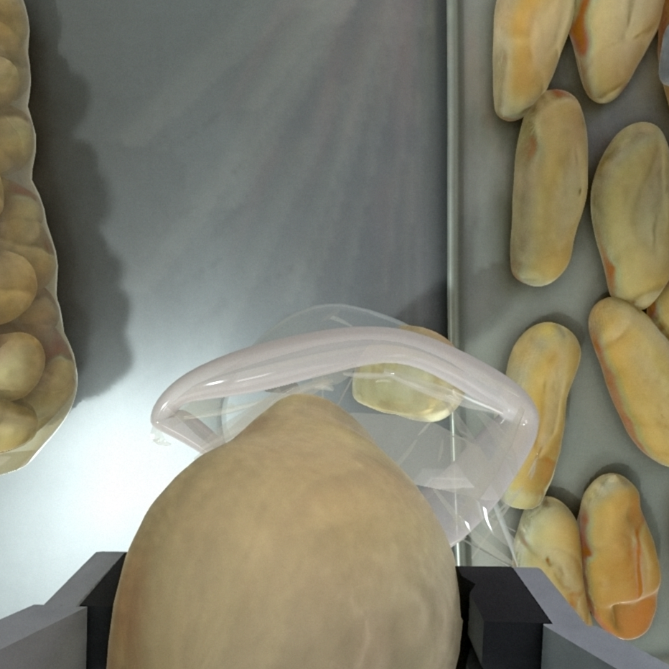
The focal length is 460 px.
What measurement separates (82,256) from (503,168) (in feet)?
1.24

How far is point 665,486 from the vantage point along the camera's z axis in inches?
16.24

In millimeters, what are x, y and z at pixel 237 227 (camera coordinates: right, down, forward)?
(-86, -94, 402)

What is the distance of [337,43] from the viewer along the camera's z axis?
1.288ft

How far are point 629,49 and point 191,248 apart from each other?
39.1 centimetres

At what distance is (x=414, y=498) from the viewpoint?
0.265 feet

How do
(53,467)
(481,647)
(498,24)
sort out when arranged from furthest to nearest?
(53,467), (498,24), (481,647)

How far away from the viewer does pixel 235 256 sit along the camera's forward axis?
1.324 feet

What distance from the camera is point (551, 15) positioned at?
34.9cm

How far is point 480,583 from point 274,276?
0.35 meters

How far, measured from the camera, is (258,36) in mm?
392

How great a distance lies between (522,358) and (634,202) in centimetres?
14.8

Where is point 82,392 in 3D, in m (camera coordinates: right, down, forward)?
(-0.226, 0.052, 0.411)

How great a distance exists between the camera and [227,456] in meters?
0.06

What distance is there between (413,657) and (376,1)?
46.6 centimetres

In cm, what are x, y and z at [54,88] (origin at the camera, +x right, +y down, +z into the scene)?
(-24.4, -21.5, 39.5)

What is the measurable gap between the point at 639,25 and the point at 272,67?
294 mm

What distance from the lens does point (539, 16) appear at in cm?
34.8

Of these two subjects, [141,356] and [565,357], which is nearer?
[565,357]

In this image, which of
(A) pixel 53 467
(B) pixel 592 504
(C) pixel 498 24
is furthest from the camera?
(A) pixel 53 467

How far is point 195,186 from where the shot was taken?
40.0 centimetres

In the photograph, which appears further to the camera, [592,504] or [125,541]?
[125,541]

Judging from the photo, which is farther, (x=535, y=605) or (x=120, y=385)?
(x=120, y=385)
